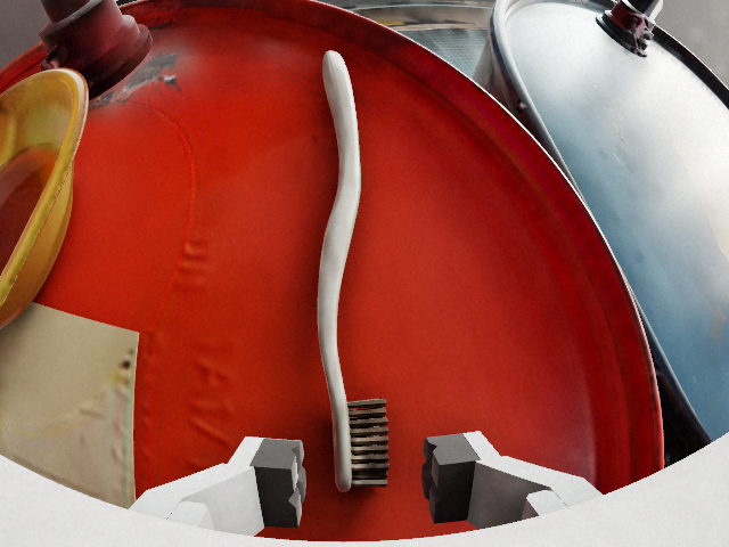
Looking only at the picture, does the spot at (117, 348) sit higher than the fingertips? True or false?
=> True.
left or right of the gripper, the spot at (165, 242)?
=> Left.
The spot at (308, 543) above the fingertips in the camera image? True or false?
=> False.
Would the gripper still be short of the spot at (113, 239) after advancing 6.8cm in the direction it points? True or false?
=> False.
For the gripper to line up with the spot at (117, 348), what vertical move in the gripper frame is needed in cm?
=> 2.4cm up.
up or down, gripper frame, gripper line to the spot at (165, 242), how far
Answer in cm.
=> 6.1cm up.
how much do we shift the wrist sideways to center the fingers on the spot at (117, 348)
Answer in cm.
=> 8.4cm left.
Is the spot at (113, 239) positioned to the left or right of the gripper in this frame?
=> Left.
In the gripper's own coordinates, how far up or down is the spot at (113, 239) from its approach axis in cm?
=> 6.3cm up.
